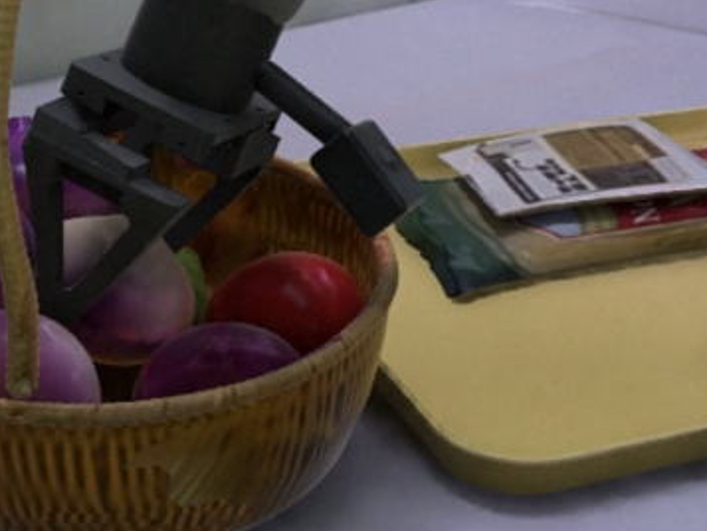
Tell me which of the white printed sachet at pixel x=543, y=163 and point x=509, y=100 is more distant from the lens.
Point x=509, y=100.
how far away is point x=50, y=361 from the camera in this shot
Roughly is fine. Don't use digits.
Seventy-eight centimetres.
For this image, determine the depth of point x=674, y=460. Roughly is fine. Don't use digits.
Eighty-eight centimetres.
Next, the distance between the white printed sachet at pixel x=543, y=163 and point x=50, y=361. Roughly is fine. Don't use digits.
Thirty-seven centimetres.
If I drew a straight line from point x=509, y=100 to point x=674, y=460, how long would it be? Roughly is fine. Don't use digits.
Forty-one centimetres.
